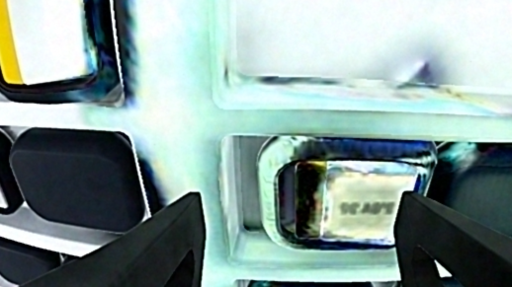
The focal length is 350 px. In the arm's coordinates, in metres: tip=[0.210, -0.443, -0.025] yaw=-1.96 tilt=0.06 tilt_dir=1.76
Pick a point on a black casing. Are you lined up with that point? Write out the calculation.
Black casing: at (24, 57)
Going straight down, the gripper lands at: (302, 197)
Gap right in the picture ≈ -0.074 m
Gap up in the picture ≈ 0.042 m
Picture right, in the arm's axes = (cos(yaw), sin(yaw)) = (cos(-1.96), sin(-1.96)) = (-0.379, -0.925)
Picture up, in the arm's axes = (-sin(yaw), cos(yaw)) = (0.925, -0.379)
Move = gap right × picture right + gap up × picture up = -0.074 × (-0.379, -0.925) + 0.042 × (0.925, -0.379) = (0.067, 0.053) m
New position = tip + move = (0.210, -0.443) + (0.067, 0.053) = (0.277, -0.390) m
Length of the move = √(0.067² + 0.053²) = 0.085 m
Lined up (within 0.02 m)? 0.085 ≥ 0.02, so no
